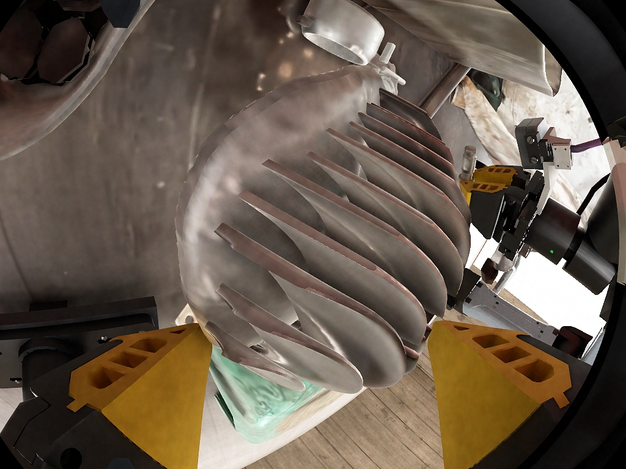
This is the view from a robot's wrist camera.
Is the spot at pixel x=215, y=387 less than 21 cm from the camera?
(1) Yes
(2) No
(2) No
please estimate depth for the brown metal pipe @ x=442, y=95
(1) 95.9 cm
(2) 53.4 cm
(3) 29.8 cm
(3) 29.8 cm
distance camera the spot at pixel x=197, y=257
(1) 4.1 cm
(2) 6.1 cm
(2) 6.1 cm
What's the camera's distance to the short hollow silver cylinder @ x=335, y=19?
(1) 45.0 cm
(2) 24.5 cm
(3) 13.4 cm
(3) 13.4 cm
